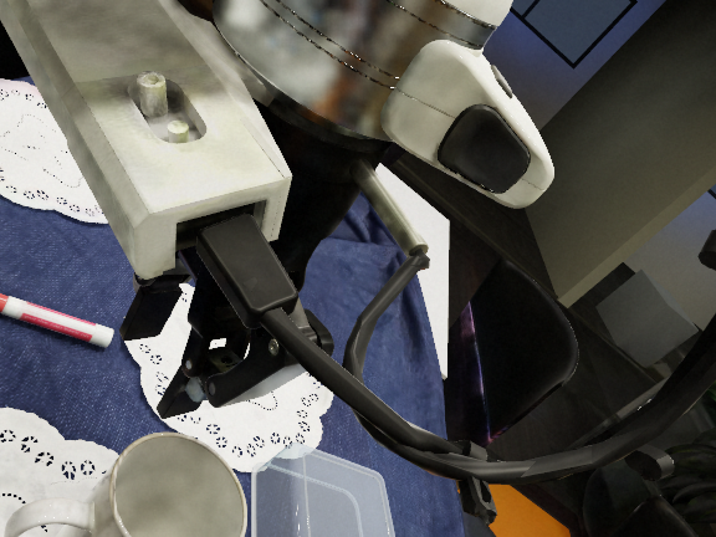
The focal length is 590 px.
1. Can you tell how far the spot at (475, 40) is from the camera? Measure in m. A rough figure will do. Just the number.
0.19
2. Please report the distance between the lens and the marker @ (100, 333). Measure in m. A rough figure will do. Just the number.
0.54
3. Please compute the straight-line distance between the marker @ (100, 333) and the spot at (25, 216). Measure in m. A rough figure will do. Just the number.
0.17
4. Estimate the distance from the camera to the spot at (14, 68). Measure in m. A rough figure will do. Just the number.
1.14
5. Depth of the spot at (259, 308) from the viewer? Measure in m. A rough figure will do. Just the number.
0.12
